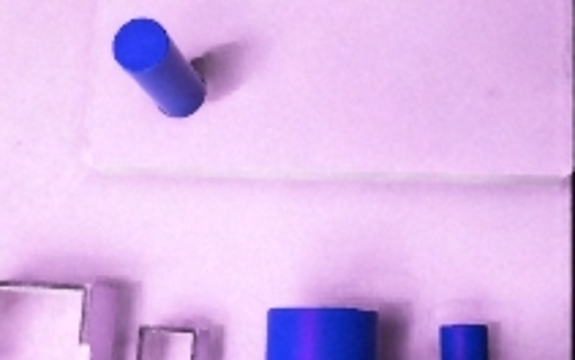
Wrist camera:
> Could you figure out which of pixel (53, 96) and the blue cylinder peg seen at (162, 66) is farther away?
pixel (53, 96)
> Give me the difference in range between pixel (42, 107) and pixel (532, 260), the first being farther. In cm, please. A rough figure will do.
4
> Quick check: how far is the blue cylinder peg seen at (162, 66) from pixel (42, 107)? In cm, please. A rough figure will do.
8
> What depth would a depth sensor at the camera report for pixel (317, 167)? In cm, please. A rough figure will do.
22
> If I'm looking through this camera, how far away is pixel (72, 211)? In cm, please. A rough figure will do.
24
